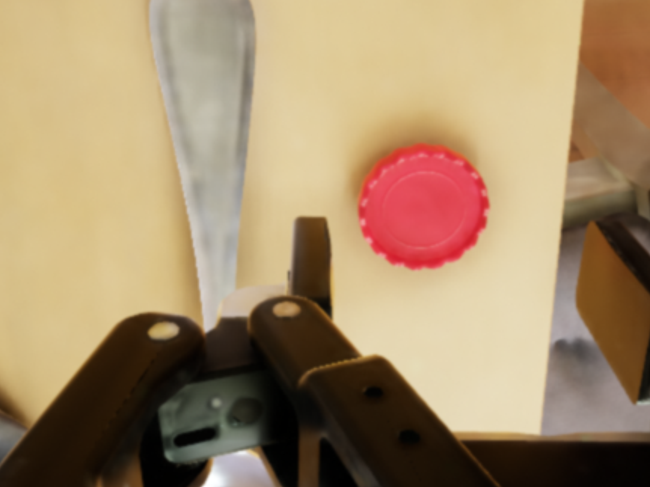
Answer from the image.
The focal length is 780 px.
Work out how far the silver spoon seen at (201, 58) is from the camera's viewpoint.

176 mm

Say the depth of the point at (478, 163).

191 mm

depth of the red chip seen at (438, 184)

188 mm

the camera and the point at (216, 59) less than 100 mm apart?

No

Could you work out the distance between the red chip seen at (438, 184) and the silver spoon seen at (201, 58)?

63 mm

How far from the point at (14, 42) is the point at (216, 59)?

45 mm

